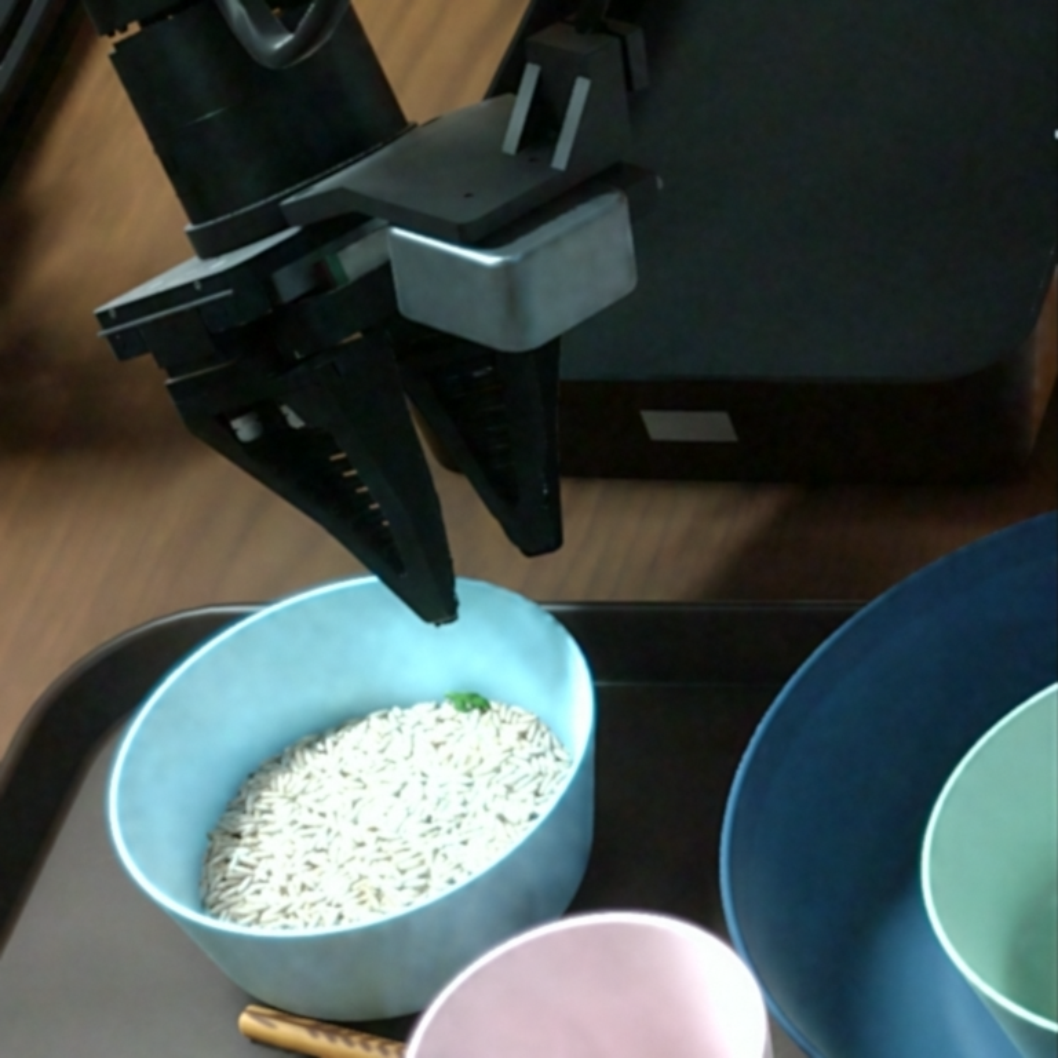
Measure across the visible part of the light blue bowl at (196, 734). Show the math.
Real size ~ 11.9 cm
Edge pixels: (176, 922), (579, 649)
Size in pixels = sqrt((579 - 176)**2 + (922 - 649)**2) = 487 px
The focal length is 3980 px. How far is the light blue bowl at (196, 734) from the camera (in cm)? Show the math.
Distance from the camera = focal length * real size / size in pixels = 3980 * 11.9 / 487 = 97.3 cm
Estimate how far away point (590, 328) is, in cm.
112.3
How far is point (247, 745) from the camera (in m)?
0.995
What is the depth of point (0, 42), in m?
1.291
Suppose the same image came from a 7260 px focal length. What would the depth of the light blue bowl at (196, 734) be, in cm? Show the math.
Distance from the camera = focal length * real size / size in pixels = 7260 * 11.9 / 487 = 177.4 cm
